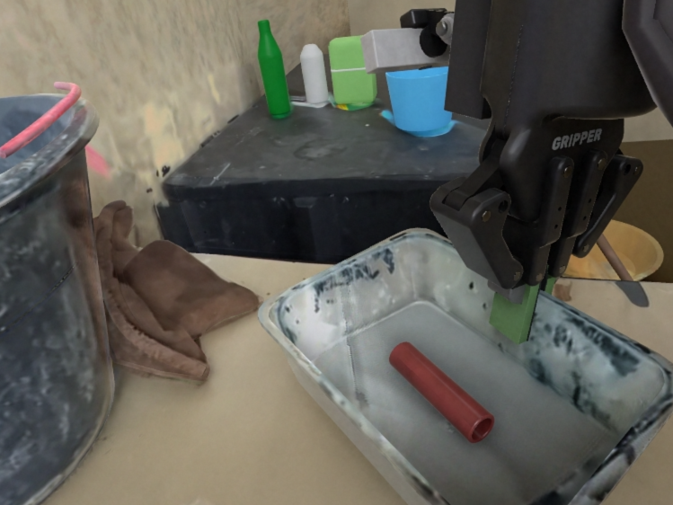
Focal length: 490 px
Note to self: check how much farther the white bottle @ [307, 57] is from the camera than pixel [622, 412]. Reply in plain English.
Something like 80.9 cm.
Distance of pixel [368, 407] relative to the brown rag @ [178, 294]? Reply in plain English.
Best guess: 19.8 cm.
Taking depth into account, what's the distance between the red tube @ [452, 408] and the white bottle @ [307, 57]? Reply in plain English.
I'd say 94.5 cm.
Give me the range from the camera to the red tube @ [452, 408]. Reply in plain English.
That's 24.6 cm.
